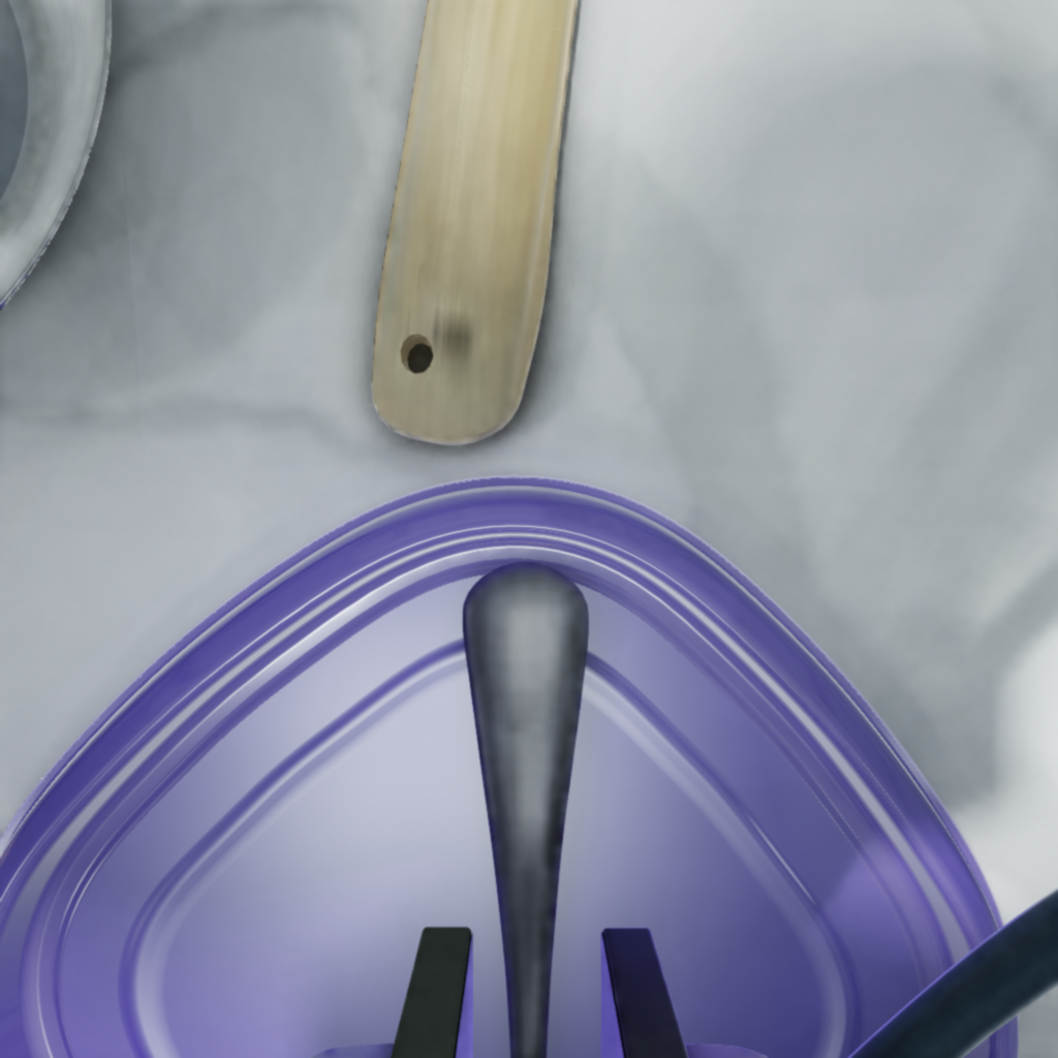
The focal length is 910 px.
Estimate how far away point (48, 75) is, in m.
0.163
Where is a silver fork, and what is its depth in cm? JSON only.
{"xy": [509, 633], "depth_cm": 16.1}
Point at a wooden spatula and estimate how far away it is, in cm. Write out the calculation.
Pixel: (456, 215)
Edge pixels: (392, 205), (551, 228)
Apparent size = √((551 - 392)² + (228 - 205)²) = 161 px
Physical size ≈ 2.8 cm
Distance = focal length × physical size / apparent size = 910 × 2.8 / 161 = 15.8 cm
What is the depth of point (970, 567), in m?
0.167
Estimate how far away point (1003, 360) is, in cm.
16.6
